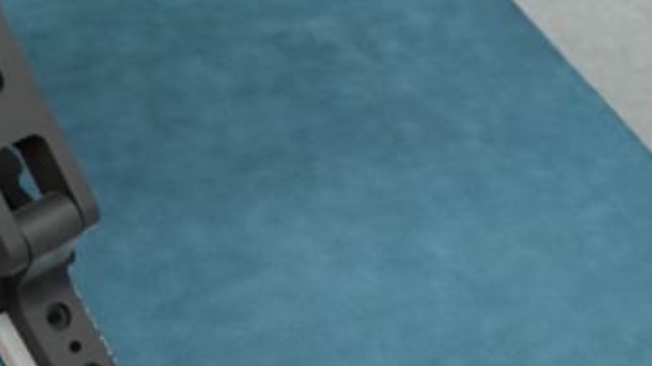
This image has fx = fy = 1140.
Please tell me the depth of the spot at pixel [444, 349] as seen from the camera. Answer in millimetres. Answer in a sentence.
The depth of the spot at pixel [444, 349] is 531 mm.
Identify the one closer to the camera: the spot at pixel [255, 303] or the spot at pixel [357, 31]. Answer in a sentence.
Between the spot at pixel [357, 31] and the spot at pixel [255, 303], the nearer to the camera turns out to be the spot at pixel [255, 303].
Depth estimate for the spot at pixel [438, 178], please. Answer in millimetres. Answer in a sentence.
The distance between the lens and the spot at pixel [438, 178] is 611 mm.
Tell me if the spot at pixel [429, 341] is farther away than the spot at pixel [282, 153]. Answer yes or no.
no
How far does the camera sit from the spot at pixel [326, 311], in millimetres? Answer in a sentence.
The spot at pixel [326, 311] lies at roughly 542 mm from the camera.
I want to know how far the spot at pixel [282, 153] is from the spot at pixel [326, 311]. Answer in millimetres. Answer in a sentence.
The distance of the spot at pixel [282, 153] from the spot at pixel [326, 311] is about 109 mm.
